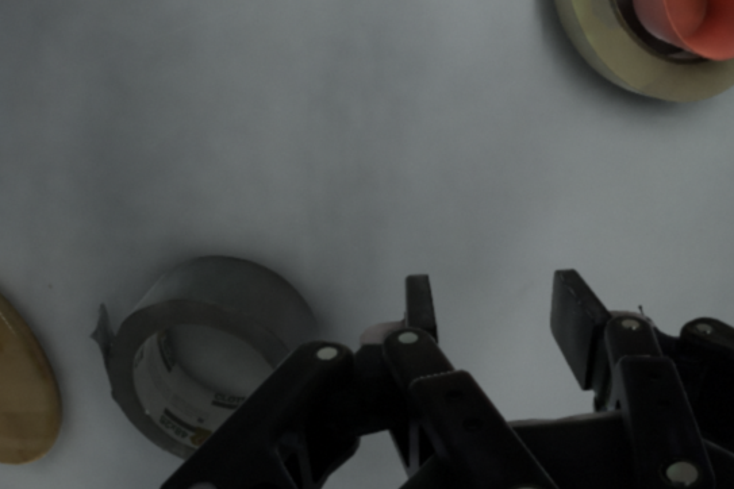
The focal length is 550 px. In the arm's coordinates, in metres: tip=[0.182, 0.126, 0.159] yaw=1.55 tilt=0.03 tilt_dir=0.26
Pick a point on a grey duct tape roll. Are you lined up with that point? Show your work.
Grey duct tape roll: at (269, 322)
Spot straight below the gripper: (450, 204)
Gap right in the picture ≈ -0.083 m
Gap up in the picture ≈ -0.037 m
Picture right, in the arm's axes = (cos(yaw), sin(yaw)) = (cos(1.55), sin(1.55)) = (0.021, 1.000)
Picture up, in the arm's axes = (-sin(yaw), cos(yaw)) = (-1.000, 0.021)
Move = gap right * picture right + gap up * picture up = -0.083 * (0.021, 1.000) + (-0.037) * (-1.000, 0.021) = (0.035, -0.084) m
New position = tip + move = (0.182, 0.126) + (0.035, -0.084) = (0.217, 0.042) m
Length of the move = sqrt(0.035^2 + (-0.084)^2) = 0.091 m
Lined up (within 0.02 m)? 0.091 >= 0.02, so no
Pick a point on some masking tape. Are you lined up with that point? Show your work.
Masking tape: at (580, 4)
Spot straight below the gripper: (450, 204)
Gap right in the picture ≈ 0.052 m
Gap up in the picture ≈ 0.095 m
Picture right, in the arm's axes = (cos(yaw), sin(yaw)) = (cos(1.55), sin(1.55)) = (0.021, 1.000)
Picture up, in the arm's axes = (-sin(yaw), cos(yaw)) = (-1.000, 0.021)
Move = gap right * picture right + gap up * picture up = 0.052 * (0.021, 1.000) + 0.095 * (-1.000, 0.021) = (-0.094, 0.054) m
New position = tip + move = (0.182, 0.126) + (-0.094, 0.054) = (0.088, 0.180) m
Length of the move = sqrt((-0.094)^2 + 0.054^2) = 0.108 m
Lined up (within 0.02 m)? 0.108 >= 0.02, so no
